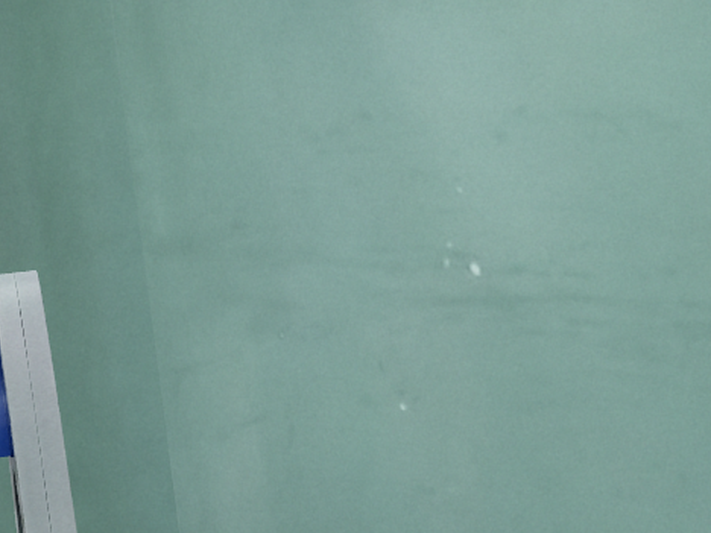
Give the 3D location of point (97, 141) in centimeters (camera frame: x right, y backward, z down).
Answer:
(-23.4, -127.9, -11.3)

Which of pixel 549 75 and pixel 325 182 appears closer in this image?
pixel 549 75

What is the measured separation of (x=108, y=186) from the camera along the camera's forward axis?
1.280 m

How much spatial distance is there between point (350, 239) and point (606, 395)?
0.809 feet

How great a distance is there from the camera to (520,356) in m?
0.987

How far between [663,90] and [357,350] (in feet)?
1.113

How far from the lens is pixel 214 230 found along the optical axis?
118.8 cm

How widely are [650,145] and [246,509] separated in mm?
527

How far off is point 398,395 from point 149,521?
37.3cm

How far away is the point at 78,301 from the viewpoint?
134.7 cm

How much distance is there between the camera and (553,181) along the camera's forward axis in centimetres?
94.2

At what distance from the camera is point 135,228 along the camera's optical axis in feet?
4.143

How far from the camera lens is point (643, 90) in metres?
0.884

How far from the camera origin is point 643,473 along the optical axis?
93.3 centimetres

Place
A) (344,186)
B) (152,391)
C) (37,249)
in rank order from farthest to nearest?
(37,249) > (152,391) > (344,186)

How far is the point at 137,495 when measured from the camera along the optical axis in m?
1.336

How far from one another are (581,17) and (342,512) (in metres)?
0.457

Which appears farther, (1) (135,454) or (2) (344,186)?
(1) (135,454)

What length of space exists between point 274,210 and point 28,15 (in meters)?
0.358

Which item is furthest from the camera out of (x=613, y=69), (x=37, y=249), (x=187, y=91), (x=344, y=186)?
(x=37, y=249)

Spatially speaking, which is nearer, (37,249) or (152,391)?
(152,391)

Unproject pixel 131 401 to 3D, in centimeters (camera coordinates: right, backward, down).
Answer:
(-21.1, -131.5, 12.7)

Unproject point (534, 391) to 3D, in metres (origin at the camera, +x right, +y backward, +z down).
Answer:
(0.125, -0.984, 0.087)
